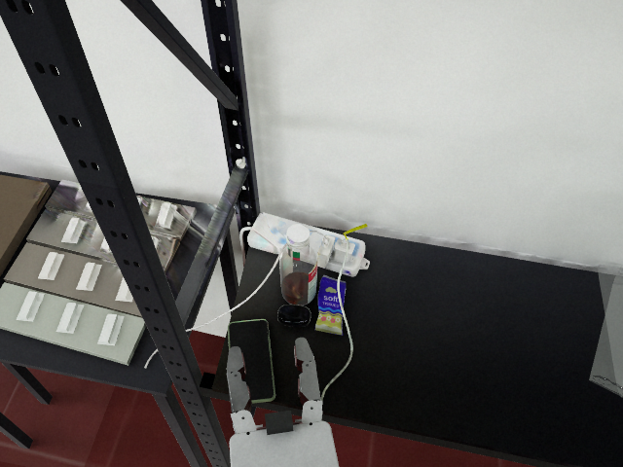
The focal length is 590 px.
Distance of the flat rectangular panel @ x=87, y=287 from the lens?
Approximately 115.8 centimeters.
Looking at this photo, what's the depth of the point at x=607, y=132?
It's roughly 97.2 centimeters from the lens.
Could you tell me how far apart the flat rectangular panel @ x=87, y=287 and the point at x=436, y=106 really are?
Estimated: 74.8 centimeters.
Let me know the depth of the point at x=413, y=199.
About 121.1 centimeters.
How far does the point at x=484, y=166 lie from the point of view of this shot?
Its depth is about 109.4 centimeters.
